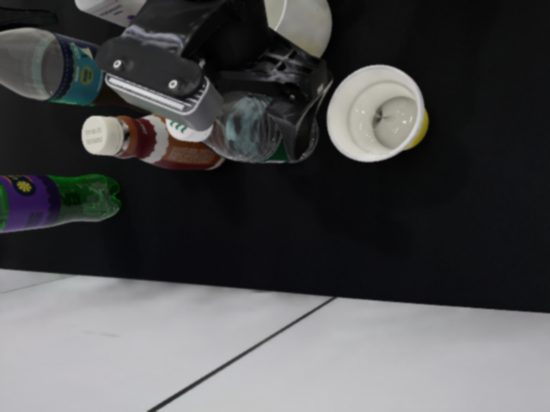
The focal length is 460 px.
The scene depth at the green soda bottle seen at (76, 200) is 547mm.
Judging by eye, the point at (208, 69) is 302mm from the camera.
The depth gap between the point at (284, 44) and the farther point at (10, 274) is 393mm.
